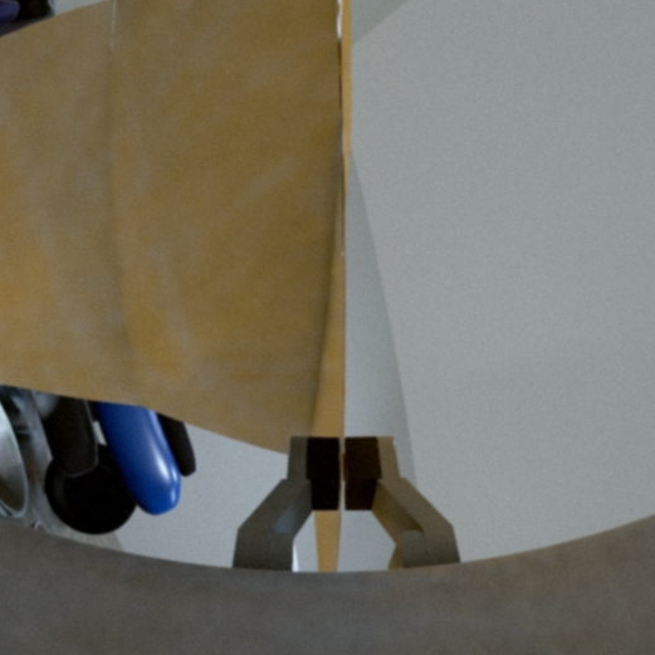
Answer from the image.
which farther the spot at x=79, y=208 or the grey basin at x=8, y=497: The grey basin at x=8, y=497
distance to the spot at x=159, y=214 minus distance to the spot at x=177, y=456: -126.3 centimeters
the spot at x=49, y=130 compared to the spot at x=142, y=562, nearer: The spot at x=142, y=562
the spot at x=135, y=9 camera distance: 19.0 centimeters
